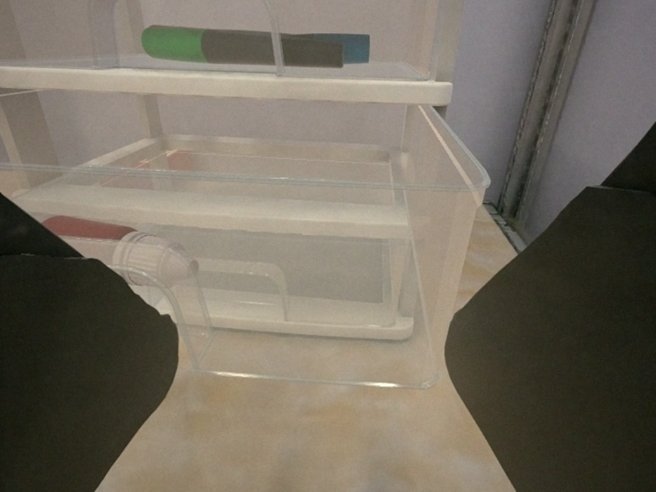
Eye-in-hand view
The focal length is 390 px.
Q: What distance separates the surface at (635, 362) from the camera? No need to be exact.
A: Approximately 4 centimeters.
Q: What's the spatial distance between the surface at (479, 355) and the surface at (359, 407)? No need to be exact.
A: Approximately 12 centimeters.
Q: What's the range from the camera to the surface at (503, 128)? No need to be exact.
A: Somewhere near 47 centimeters.
Q: Which one is farther, camera-wise: the surface at (582, 164) or the surface at (359, 407)?
A: The surface at (582, 164), by depth.
Q: Can you tell how far the surface at (479, 355) is from the camera? No need to be exact.
A: About 8 centimeters from the camera.
Q: the depth at the surface at (487, 196)? No need to be exact.
A: I'd estimate 51 centimeters.
Q: From this vantage point, how far off is the surface at (474, 307)? No need to be exact.
A: The surface at (474, 307) sits about 8 centimeters away.
